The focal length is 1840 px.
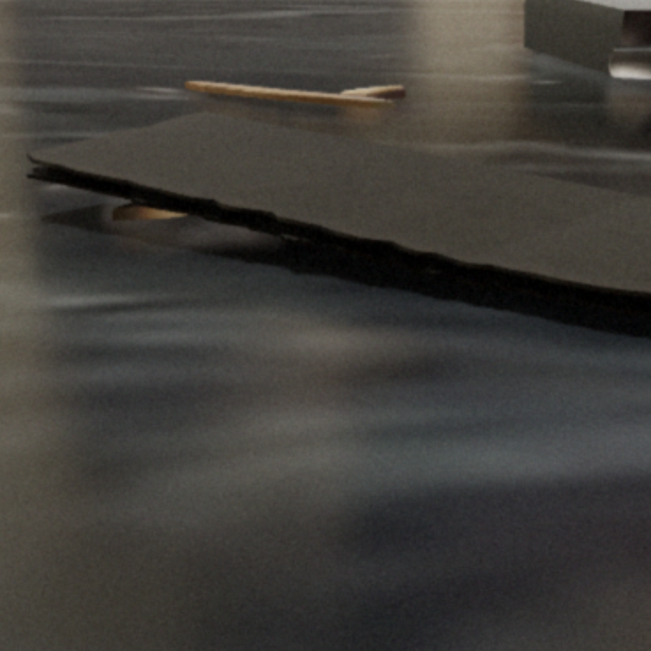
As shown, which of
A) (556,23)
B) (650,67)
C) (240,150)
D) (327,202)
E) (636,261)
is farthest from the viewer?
(556,23)

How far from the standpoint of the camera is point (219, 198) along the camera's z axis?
0.203m

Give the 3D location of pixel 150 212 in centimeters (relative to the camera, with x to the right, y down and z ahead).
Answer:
(-2.0, -1.3, 21.8)

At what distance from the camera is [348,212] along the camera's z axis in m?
0.197

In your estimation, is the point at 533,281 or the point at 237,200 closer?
the point at 533,281

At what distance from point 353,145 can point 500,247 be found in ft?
0.153

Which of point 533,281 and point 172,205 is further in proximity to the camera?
point 172,205

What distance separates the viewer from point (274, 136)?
0.231 meters

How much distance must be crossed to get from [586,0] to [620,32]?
0.075 feet

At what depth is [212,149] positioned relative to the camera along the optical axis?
226mm

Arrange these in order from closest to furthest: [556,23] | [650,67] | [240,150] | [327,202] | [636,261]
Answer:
[636,261], [327,202], [240,150], [650,67], [556,23]

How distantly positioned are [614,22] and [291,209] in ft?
0.558

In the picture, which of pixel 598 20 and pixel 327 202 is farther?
pixel 598 20

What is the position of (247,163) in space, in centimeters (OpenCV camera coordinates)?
(-0.9, -1.9, 21.8)

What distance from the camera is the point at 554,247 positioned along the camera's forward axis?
182 millimetres

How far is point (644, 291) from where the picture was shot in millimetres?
165

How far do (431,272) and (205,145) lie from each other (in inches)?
2.15

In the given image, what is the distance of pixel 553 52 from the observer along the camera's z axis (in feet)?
1.272

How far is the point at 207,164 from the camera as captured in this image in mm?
218

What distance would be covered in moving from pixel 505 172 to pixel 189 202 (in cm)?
3.6

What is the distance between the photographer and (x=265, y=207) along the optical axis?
0.654 ft

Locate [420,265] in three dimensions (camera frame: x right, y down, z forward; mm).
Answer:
(10, -6, 185)

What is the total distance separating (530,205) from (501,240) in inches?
0.54
